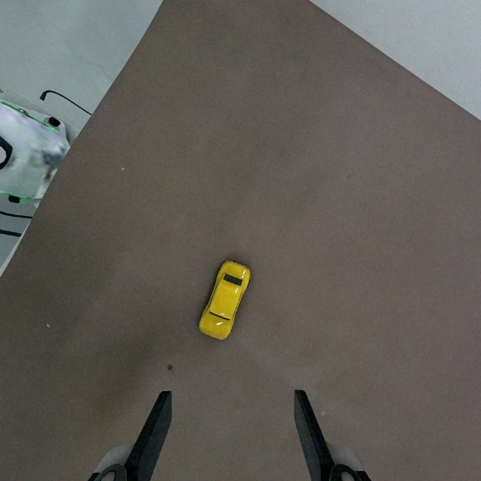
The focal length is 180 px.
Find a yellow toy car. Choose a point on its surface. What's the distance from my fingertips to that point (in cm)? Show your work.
Where the fingertips would meet: at (233, 388), depth ~ 12.4 cm
Yellow toy car: at (211, 321), depth ~ 23.7 cm
Ahead = object depth - fingertip depth = 23.7 - 12.4 = 11.3 cm
Right of the fingertips ~ -3.4 cm
Down from the fingertips ~ 0.5 cm
Distance = sqrt(ahead**2 + right**2 + down**2) = sqrt(11.3**2 + (-3.4)**2 + 0.5**2) = 11.8 cm
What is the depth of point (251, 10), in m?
0.248
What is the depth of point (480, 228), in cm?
25.1
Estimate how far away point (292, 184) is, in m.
0.255
